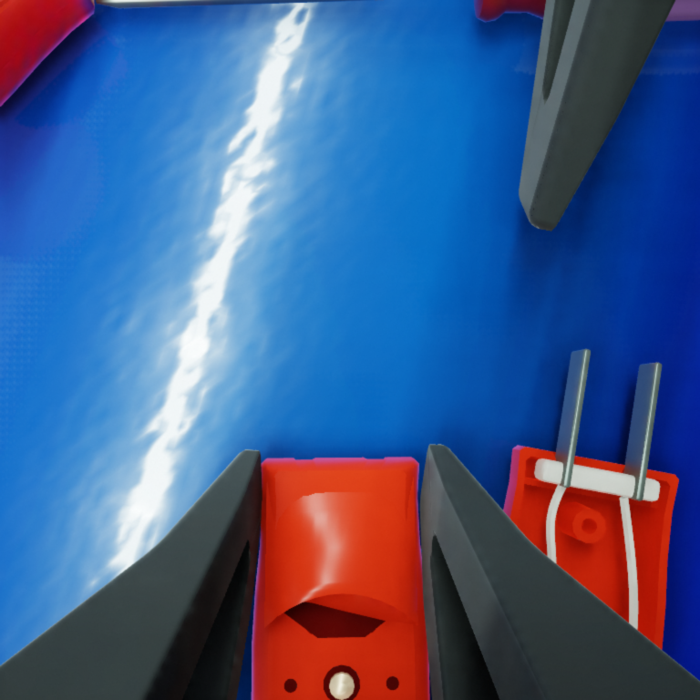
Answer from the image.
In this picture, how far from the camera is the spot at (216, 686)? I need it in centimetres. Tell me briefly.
9.1 cm from the camera.
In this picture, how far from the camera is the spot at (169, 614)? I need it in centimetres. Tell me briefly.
6.4 cm from the camera.
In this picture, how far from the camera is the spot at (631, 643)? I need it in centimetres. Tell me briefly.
5.9 cm from the camera.
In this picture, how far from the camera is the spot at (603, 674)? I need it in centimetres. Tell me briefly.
5.4 cm from the camera.
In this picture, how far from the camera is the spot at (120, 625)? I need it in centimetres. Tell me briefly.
6.2 cm from the camera.
